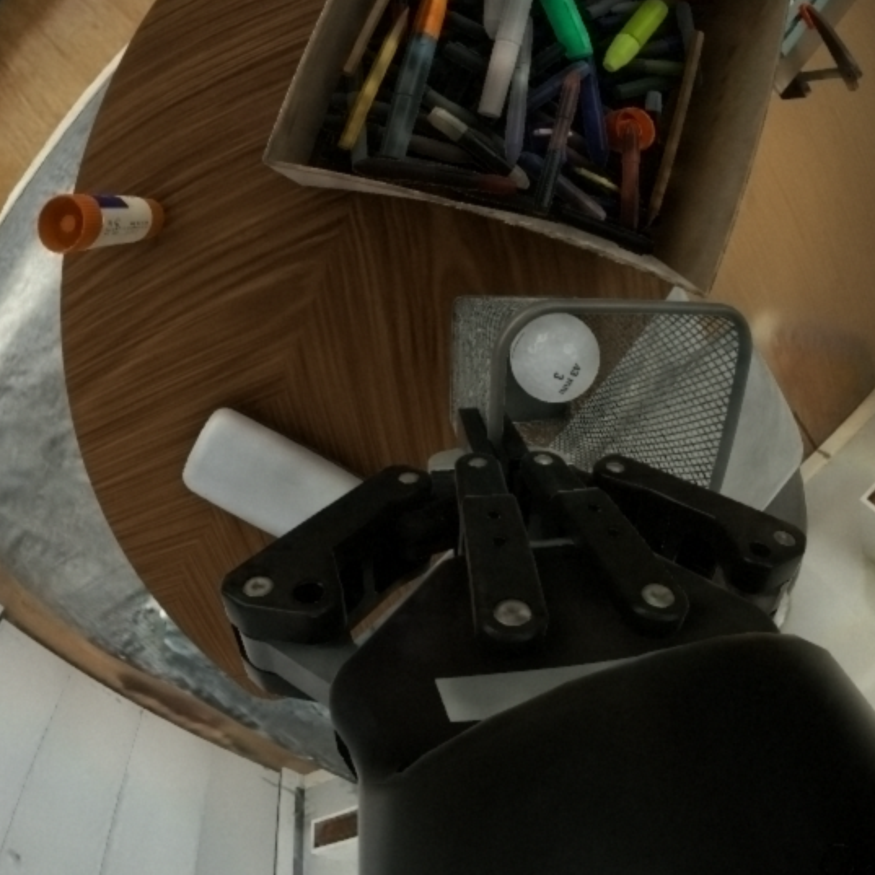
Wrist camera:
> The glue stick at (100, 214) is the target. How far do I shift sideways and vertically to align?
159 millimeters to the left and 84 millimeters up.
> Which way is the marker at (505, 49) from the gripper, left or right?
Right.
> In this picture, the brown pencil at (351, 56) is left of the gripper or right?
Left.
> In gripper-forward terms, how far away is the marker at (505, 49) from the tips?
Around 99 millimeters.
> Distance from the end of the fingers to the reddish-brown pen at (566, 100), please.
Around 184 millimeters.
> Along the tool's pointing axis, how far past the tip is the glue stick at (100, 214)?
Around 59 millimeters.
> how much further forward from fingertips to the brown pencil at (351, 56)
Around 97 millimeters.
